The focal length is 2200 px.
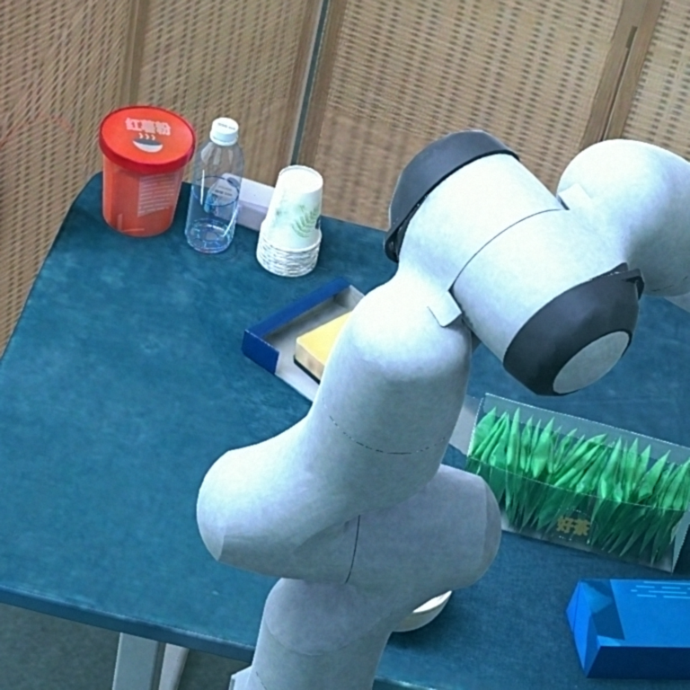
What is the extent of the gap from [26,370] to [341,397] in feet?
2.809

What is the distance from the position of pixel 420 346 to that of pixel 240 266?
3.424 ft

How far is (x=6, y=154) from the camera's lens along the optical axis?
9.147 ft

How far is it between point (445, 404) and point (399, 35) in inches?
67.17

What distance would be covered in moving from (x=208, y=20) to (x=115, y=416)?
845mm

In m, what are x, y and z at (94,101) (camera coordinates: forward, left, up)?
(2.888, 0.329, 0.319)

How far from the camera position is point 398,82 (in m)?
3.314

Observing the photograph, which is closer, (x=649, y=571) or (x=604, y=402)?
(x=649, y=571)

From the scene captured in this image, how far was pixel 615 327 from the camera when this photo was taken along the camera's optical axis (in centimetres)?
157.1

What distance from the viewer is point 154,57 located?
2981 millimetres

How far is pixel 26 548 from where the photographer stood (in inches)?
88.01

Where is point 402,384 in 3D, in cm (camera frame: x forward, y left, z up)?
(160.7, -4.2, -2.9)

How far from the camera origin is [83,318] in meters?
2.509

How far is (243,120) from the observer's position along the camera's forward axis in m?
3.301

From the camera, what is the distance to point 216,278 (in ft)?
8.529

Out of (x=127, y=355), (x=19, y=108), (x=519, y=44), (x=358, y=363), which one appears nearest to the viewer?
(x=358, y=363)

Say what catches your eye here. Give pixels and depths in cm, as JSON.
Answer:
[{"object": "clear water bottle", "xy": [219, 207], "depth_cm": 258.4}, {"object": "clear box", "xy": [630, 527], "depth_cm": 231.5}, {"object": "green sachet", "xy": [611, 472], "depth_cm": 231.8}]

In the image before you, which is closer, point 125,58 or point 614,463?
point 614,463
